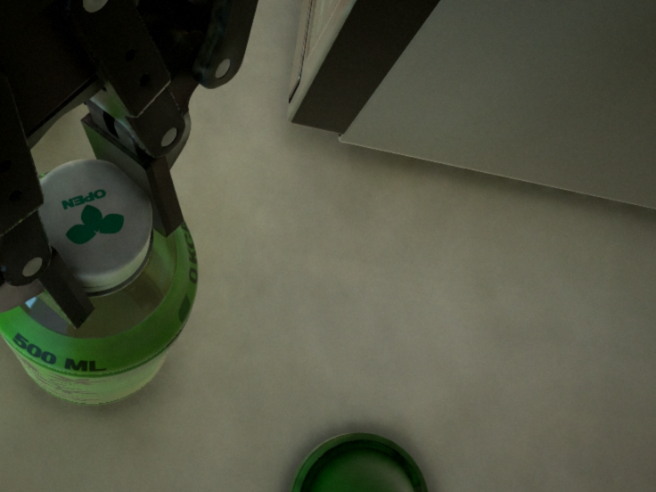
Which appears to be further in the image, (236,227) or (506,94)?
(236,227)

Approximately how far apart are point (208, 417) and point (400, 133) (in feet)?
0.542

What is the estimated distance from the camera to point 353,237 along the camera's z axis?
1.503 ft

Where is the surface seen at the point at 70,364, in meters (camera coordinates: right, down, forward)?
(-0.074, 0.034, 0.252)

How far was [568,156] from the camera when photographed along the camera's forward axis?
16.53 inches

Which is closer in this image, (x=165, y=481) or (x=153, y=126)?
(x=153, y=126)

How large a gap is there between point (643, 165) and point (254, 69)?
0.205m

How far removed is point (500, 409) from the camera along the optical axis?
45.5 centimetres

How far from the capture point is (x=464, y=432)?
44.8 centimetres

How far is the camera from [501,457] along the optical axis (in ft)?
1.474

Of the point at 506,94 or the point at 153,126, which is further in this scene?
the point at 506,94

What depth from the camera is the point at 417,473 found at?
16.75 inches

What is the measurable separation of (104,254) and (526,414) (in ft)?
1.007

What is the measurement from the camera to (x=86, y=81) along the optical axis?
165 millimetres

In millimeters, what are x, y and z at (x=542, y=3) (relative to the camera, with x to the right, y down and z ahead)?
(73, -83, 297)

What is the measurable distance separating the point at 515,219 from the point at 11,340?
1.004 ft

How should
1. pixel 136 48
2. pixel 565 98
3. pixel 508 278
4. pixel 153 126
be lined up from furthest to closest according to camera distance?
pixel 508 278, pixel 565 98, pixel 153 126, pixel 136 48

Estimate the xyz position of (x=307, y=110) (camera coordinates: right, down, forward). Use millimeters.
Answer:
(-10, -63, 409)

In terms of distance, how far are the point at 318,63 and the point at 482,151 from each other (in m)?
0.107

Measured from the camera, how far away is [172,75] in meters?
0.193

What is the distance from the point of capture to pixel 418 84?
36.7cm

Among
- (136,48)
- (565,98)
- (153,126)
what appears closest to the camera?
(136,48)

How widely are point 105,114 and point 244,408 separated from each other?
0.822 ft
